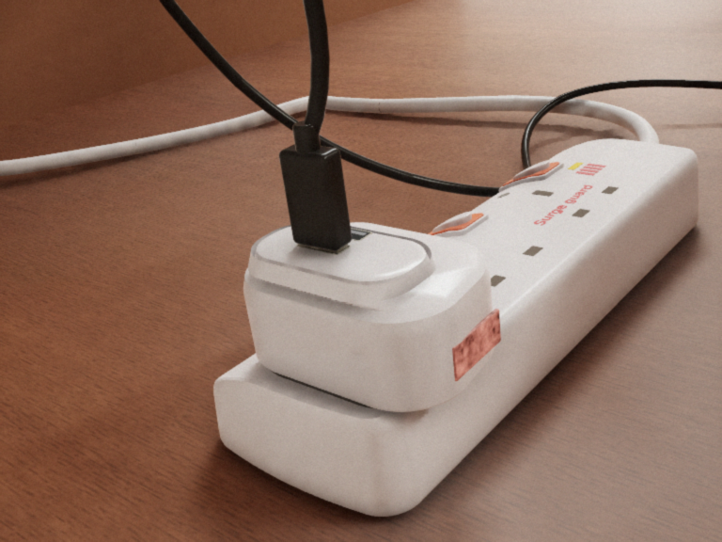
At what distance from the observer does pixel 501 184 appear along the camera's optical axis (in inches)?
15.34

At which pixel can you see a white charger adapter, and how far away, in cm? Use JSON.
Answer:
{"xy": [358, 323], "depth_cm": 18.3}

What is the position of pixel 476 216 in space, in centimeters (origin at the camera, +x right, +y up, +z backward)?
(3.9, 1.8, -28.3)

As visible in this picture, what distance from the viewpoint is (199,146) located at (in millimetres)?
505

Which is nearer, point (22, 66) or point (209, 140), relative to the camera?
point (209, 140)

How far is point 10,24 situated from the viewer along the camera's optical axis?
1.950 ft

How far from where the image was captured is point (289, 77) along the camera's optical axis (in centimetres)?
64.3

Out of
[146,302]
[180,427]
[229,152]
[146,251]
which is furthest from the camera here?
[229,152]

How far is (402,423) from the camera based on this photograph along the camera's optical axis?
7.58 inches

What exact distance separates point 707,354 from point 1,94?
525mm

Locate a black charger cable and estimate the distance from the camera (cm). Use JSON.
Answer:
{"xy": [316, 88], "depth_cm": 18.3}

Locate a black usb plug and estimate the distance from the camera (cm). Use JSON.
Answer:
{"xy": [303, 162], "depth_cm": 18.9}

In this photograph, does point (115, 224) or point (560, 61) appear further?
point (560, 61)

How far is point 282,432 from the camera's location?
20.7cm

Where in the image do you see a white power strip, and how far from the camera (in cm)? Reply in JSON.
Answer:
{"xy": [536, 255], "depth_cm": 25.4}

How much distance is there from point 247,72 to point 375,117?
0.654 feet

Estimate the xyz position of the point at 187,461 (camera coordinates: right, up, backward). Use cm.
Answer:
(-4.8, -5.2, -23.1)

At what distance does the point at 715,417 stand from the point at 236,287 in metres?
0.18

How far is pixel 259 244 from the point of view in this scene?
20.9 centimetres

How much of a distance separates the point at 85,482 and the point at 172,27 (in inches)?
21.12

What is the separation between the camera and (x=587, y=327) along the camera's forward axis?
0.26 meters

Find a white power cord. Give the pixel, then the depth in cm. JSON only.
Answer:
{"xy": [54, 161], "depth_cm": 48.4}
